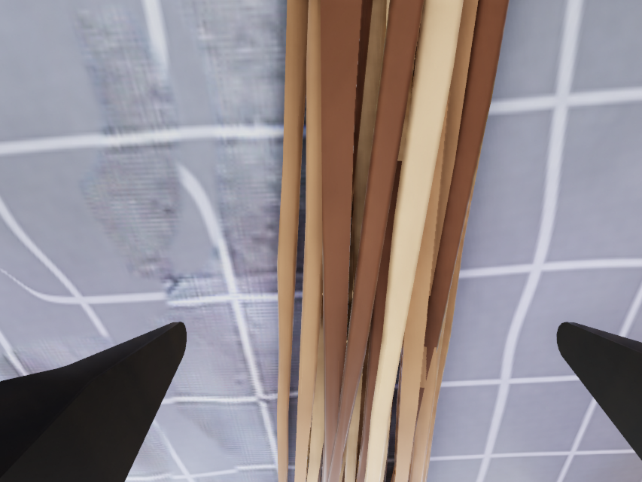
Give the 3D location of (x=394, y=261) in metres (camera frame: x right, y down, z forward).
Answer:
(0.016, 0.004, 0.086)

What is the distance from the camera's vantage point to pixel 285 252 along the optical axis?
10.8 cm

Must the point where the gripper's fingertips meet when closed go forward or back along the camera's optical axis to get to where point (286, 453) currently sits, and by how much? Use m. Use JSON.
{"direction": "forward", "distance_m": 0.069}

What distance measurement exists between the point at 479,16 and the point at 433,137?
21mm

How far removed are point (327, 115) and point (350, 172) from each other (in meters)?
0.012

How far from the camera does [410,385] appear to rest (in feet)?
0.359

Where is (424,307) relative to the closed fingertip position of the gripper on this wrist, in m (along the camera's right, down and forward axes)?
(0.013, -0.005, 0.001)

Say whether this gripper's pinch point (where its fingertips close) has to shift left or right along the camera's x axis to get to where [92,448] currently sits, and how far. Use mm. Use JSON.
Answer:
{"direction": "left", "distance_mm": 41}

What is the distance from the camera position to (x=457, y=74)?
0.072 meters

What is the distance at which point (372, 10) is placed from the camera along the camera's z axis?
0.069 meters

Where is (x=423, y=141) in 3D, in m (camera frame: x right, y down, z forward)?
(0.019, -0.018, 0.072)

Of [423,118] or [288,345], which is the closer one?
[423,118]

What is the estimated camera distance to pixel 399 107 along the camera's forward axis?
0.226ft

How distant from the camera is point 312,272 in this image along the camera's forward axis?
0.096 m

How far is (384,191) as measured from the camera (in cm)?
7.7

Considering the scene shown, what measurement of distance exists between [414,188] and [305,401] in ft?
0.255

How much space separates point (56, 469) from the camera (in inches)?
1.80

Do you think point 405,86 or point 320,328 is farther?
point 320,328

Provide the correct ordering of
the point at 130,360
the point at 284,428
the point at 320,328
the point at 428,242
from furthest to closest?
1. the point at 284,428
2. the point at 320,328
3. the point at 428,242
4. the point at 130,360

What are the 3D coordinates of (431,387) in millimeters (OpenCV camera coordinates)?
(33, 43, 118)

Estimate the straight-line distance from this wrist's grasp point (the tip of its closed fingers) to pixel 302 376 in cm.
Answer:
3.4

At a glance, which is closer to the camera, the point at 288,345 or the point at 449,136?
the point at 449,136

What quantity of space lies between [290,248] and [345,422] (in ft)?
0.182

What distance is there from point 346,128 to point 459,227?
0.113 feet

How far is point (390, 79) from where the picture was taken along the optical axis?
67 millimetres

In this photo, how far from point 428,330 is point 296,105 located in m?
0.066

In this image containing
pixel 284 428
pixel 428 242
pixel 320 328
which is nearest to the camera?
pixel 428 242
